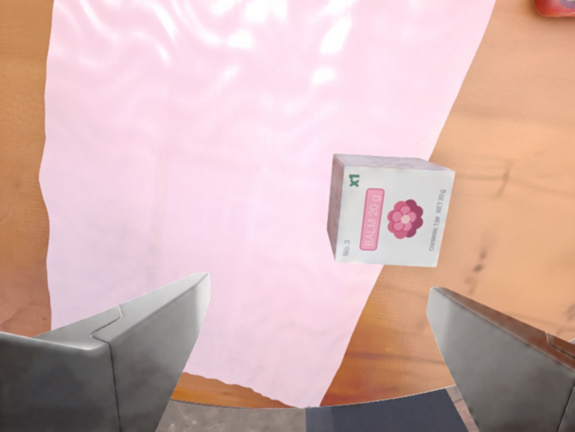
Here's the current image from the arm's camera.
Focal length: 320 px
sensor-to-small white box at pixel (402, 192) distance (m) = 0.133
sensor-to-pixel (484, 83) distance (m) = 0.161
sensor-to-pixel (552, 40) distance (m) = 0.154
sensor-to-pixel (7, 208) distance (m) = 0.188
